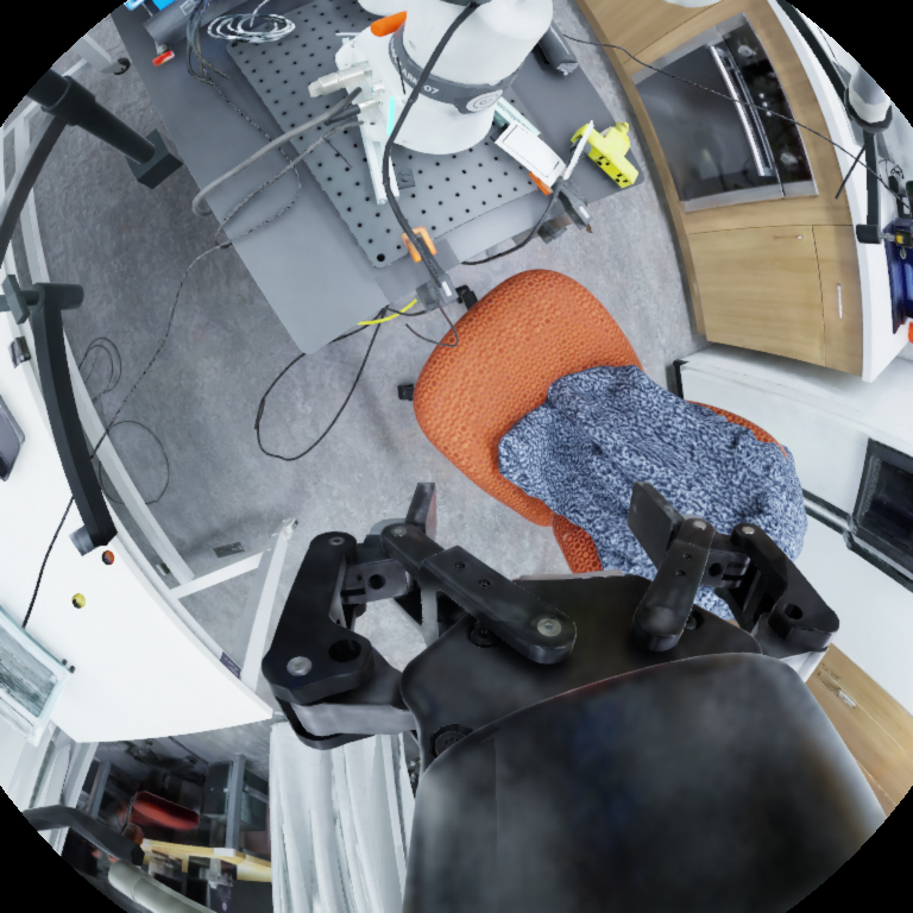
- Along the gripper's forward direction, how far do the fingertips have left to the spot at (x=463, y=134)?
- ~27.1 centimetres
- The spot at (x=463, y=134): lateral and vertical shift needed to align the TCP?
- left by 3.2 centimetres; up by 29.3 centimetres
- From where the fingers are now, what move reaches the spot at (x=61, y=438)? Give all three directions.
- left by 34.1 centimetres; up by 2.2 centimetres; forward by 2.0 centimetres
